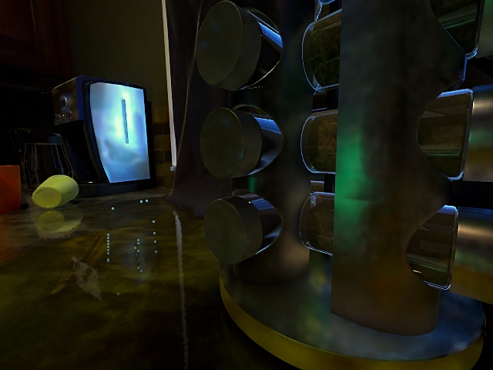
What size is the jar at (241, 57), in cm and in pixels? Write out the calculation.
Physical size ≈ 4.9 cm
Edges: (200, 29), (266, 74)
Size in the image = √((266 - 200)² + (74 - 29)²) = 80 px
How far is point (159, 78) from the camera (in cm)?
76.1
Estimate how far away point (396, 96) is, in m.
0.096
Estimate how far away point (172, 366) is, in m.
0.121
